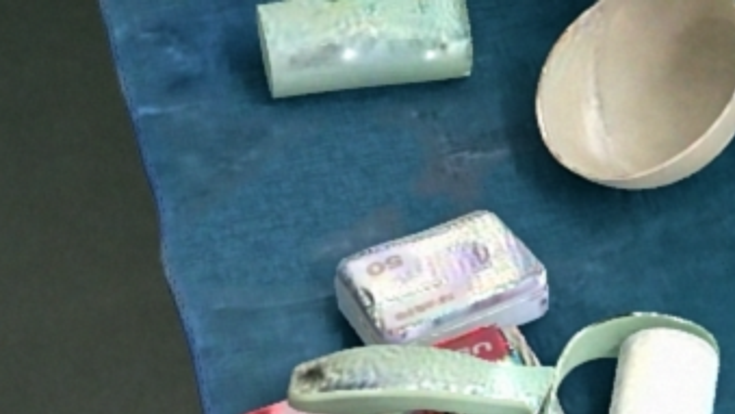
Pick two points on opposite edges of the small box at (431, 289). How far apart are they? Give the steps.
Actual size ≈ 9.4 cm
Endpoints: (347, 318), (535, 255)
Apparent size = √((535 − 347)² + (318 − 255)²) = 198 px
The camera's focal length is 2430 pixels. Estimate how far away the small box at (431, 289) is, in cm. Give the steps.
Distance = focal length × actual size / apparent size = 2430 × 9.4 / 198 = 115.4 cm
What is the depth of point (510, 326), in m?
1.15
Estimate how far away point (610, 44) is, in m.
1.23
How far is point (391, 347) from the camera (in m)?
1.11
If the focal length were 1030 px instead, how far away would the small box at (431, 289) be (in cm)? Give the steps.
Distance = focal length × actual size / apparent size = 1030 × 9.4 / 198 = 48.9 cm
